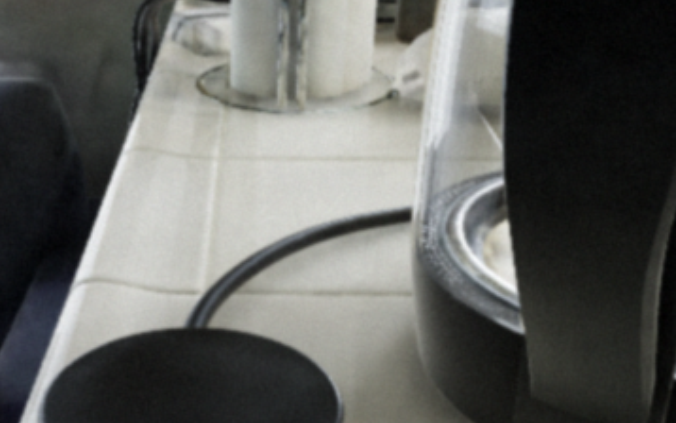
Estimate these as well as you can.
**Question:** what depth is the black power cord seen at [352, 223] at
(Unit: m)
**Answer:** 0.408m

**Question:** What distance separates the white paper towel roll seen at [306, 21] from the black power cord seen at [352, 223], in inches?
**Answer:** 7.5in

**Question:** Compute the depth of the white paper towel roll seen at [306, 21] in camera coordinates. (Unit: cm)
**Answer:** 56.0cm

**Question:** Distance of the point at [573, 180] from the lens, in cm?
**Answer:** 18.5cm

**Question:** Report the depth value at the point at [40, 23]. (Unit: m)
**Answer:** 1.325m

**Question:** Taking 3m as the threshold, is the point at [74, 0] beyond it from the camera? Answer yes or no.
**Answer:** no

